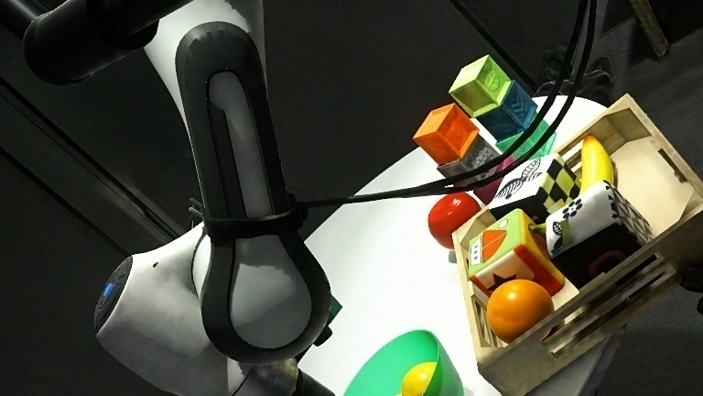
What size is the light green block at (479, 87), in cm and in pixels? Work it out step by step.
Actual size ≈ 7.5 cm
Edge pixels: (460, 105), (500, 68)
Size in the image = √((500 − 460)² + (105 − 68)²) = 54 px
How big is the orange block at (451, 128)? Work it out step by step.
Actual size ≈ 7.4 cm
Edge pixels: (427, 153), (466, 115)
Size in the image = √((466 − 427)² + (153 − 115)²) = 54 px
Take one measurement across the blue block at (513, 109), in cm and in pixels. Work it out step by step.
Actual size ≈ 7.5 cm
Edge pixels: (490, 133), (528, 95)
Size in the image = √((528 − 490)² + (133 − 95)²) = 54 px
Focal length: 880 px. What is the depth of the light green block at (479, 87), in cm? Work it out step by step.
Depth = focal length × actual size / size in the image = 880 × 7.5 / 54 = 122.2 cm
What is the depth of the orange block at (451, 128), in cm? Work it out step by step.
Depth = focal length × actual size / size in the image = 880 × 7.4 / 54 = 120.6 cm
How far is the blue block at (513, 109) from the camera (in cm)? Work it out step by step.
Depth = focal length × actual size / size in the image = 880 × 7.5 / 54 = 122.2 cm
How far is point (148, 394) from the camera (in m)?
1.667
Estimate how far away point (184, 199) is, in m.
1.842
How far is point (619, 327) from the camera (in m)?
0.860
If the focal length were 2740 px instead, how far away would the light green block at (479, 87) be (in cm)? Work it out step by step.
Depth = focal length × actual size / size in the image = 2740 × 7.5 / 54 = 380.6 cm
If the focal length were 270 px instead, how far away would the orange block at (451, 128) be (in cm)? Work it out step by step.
Depth = focal length × actual size / size in the image = 270 × 7.4 / 54 = 37.0 cm
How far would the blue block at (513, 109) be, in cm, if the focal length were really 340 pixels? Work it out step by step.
Depth = focal length × actual size / size in the image = 340 × 7.5 / 54 = 47.2 cm
